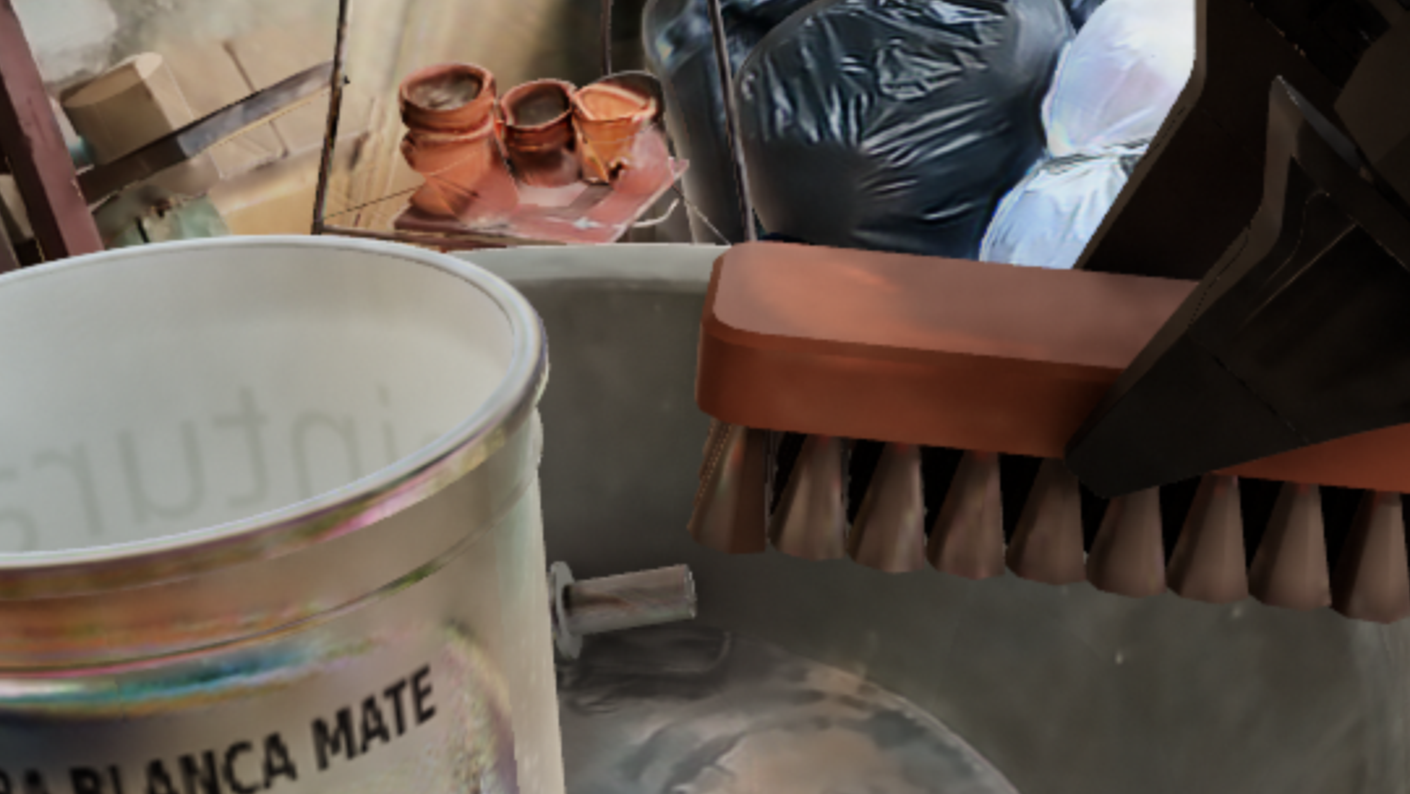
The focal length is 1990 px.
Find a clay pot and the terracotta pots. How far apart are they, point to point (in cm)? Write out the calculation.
Clay pot: at (528, 116), depth ~ 203.2 cm
Terracotta pots: at (484, 189), depth ~ 191.6 cm
Gap in the image plane ~ 9.0 cm
Depth gap = 203.2 - 191.6 = 11.6 cm
Total distance = sqrt(gap in the image plane**2 + depth gap**2) = sqrt(9.0**2 + 11.6**2) = 14.7 cm
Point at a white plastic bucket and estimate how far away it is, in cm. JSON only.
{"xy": [157, 690], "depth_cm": 37.5}
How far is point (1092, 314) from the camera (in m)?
0.354
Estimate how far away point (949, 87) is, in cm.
216.3
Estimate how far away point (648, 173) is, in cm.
196.8
